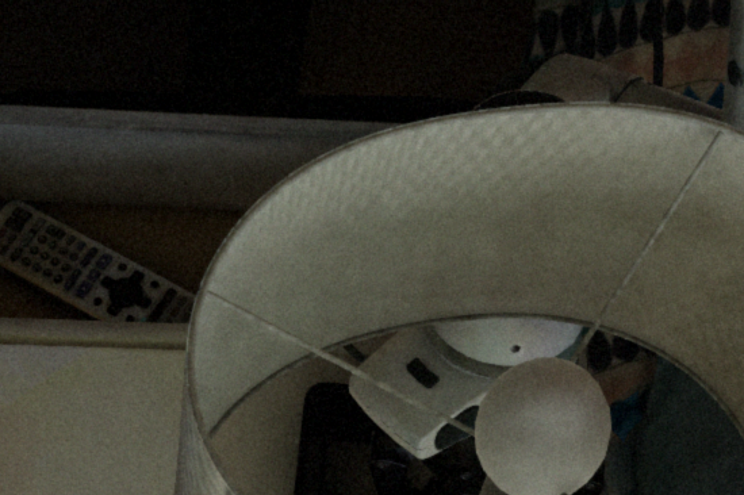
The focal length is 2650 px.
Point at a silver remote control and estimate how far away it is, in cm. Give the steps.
Position in the image: (118, 281)
Edges: (70, 305), (102, 245)
Apparent span = sqrt((102 - 70)^2 + (305 - 245)^2) = 68 px
True span: about 5.1 cm
Depth = focal length * true span / apparent span = 2650 * 5.1 / 68 = 198.7 cm
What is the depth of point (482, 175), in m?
1.169
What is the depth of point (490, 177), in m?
1.173
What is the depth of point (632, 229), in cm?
122.5
